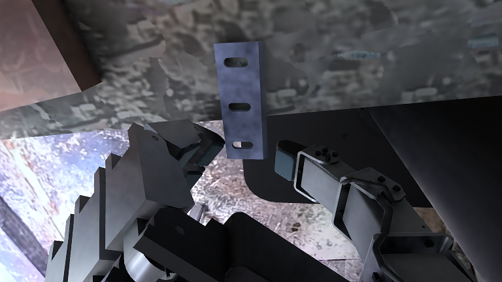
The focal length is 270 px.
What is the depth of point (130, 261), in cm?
8.9
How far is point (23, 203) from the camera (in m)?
1.399
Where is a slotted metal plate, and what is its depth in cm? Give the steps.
Location: (249, 128)
Endpoints: (238, 41), (242, 159)
Span in pixels = sqrt((242 - 238)**2 + (159 - 41)**2) = 118 px
Physical span ~ 8.8 cm
Distance = focal length * physical span / span in pixels = 270 * 8.8 / 118 = 20.1 cm
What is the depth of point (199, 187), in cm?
120.6
